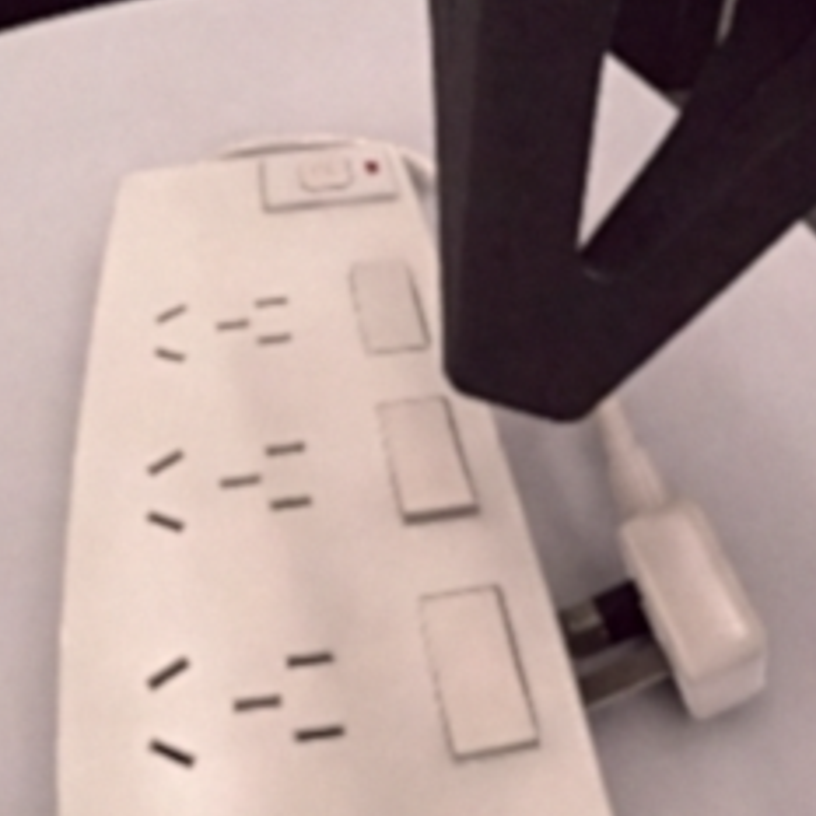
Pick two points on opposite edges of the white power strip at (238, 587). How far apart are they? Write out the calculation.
True span ~ 8.4 cm
Opposite edges: (63, 607), (535, 555)
Span in pixels = sqrt((535 - 63)**2 + (607 - 555)**2) = 475 px
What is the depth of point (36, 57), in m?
0.339
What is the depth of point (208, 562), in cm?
13.3
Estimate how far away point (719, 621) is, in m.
0.117
